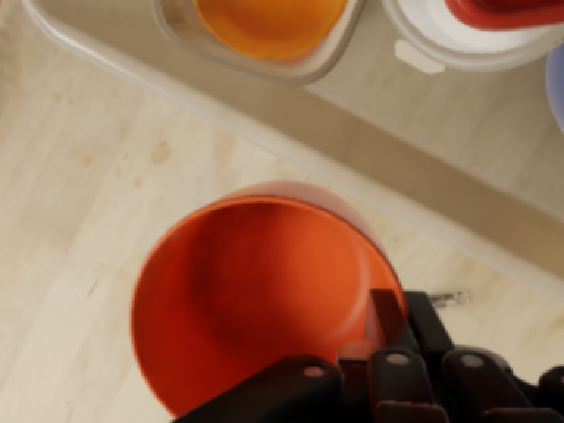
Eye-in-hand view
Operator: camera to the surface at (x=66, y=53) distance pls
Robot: 323 millimeters.
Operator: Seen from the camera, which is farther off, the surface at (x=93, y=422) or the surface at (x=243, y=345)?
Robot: The surface at (x=93, y=422).
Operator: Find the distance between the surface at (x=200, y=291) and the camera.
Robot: 198 millimeters.
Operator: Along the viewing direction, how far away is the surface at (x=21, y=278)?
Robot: 360 millimeters.
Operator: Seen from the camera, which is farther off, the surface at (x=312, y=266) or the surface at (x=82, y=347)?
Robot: The surface at (x=82, y=347).
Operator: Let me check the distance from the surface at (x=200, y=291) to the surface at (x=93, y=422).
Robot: 234 millimeters.
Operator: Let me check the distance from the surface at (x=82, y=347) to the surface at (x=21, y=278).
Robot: 56 millimeters.
